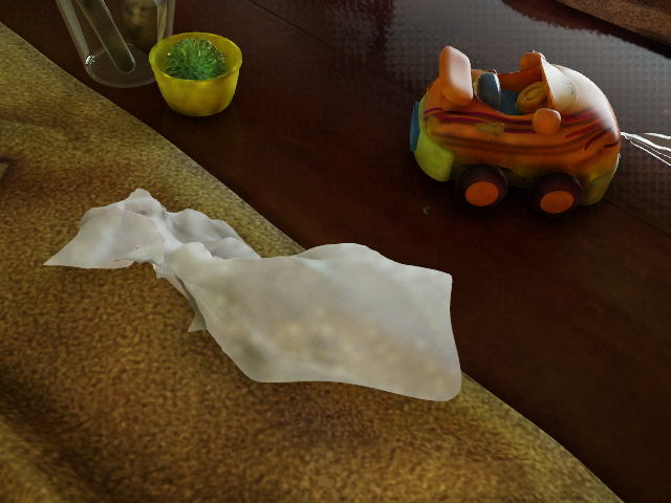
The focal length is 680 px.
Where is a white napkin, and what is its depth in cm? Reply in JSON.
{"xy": [317, 323], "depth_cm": 25.0}
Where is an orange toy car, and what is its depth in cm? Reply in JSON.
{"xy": [468, 114], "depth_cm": 37.9}
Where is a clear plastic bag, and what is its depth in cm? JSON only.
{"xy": [656, 140], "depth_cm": 45.0}
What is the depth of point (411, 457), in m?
0.28
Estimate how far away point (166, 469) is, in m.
0.26
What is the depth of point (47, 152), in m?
0.38
